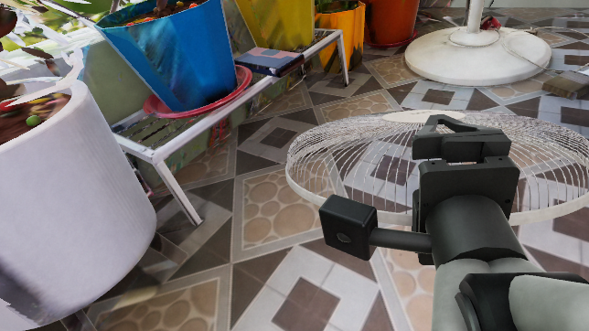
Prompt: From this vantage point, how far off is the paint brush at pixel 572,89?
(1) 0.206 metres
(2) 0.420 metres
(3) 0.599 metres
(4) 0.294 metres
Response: 3

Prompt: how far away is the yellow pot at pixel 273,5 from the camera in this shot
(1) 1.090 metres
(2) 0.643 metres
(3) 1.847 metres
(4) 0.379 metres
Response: 2

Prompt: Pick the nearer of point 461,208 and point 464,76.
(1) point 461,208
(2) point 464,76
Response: 1

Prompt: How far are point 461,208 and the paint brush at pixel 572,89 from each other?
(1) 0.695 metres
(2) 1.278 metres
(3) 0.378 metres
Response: 1

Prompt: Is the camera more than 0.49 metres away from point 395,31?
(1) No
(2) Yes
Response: 2

